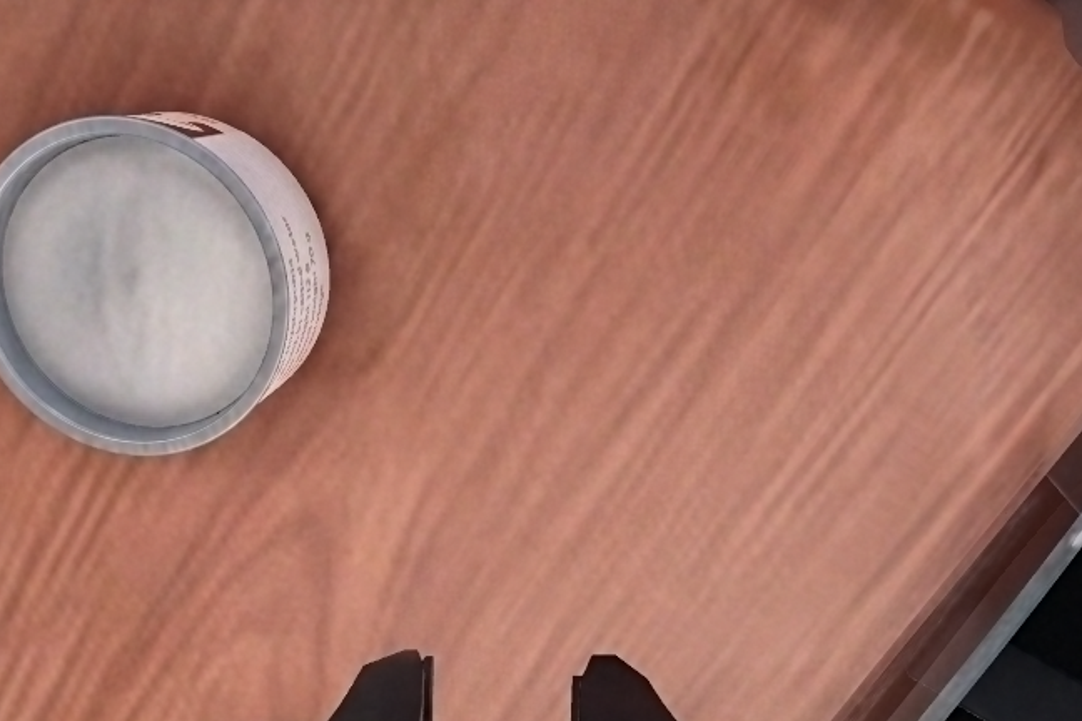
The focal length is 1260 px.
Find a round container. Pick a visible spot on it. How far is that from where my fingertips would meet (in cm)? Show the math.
Where the fingertips would meet: at (500, 708), depth ≈ 20.0 cm
Round container: at (70, 296), depth ≈ 25.6 cm
Ahead = object depth − fingertip depth = 25.6 − 20.0 = 5.6 cm
Right of the fingertips ≈ -8.7 cm
Down from the fingertips ≈ -7.4 cm
Distance = √(ahead² + right² + down²) = √(5.6² + (-8.7)² + (-7.4)²) = 12.7 cm
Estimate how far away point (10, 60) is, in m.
0.267
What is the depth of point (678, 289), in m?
0.262
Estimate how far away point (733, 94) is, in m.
0.249
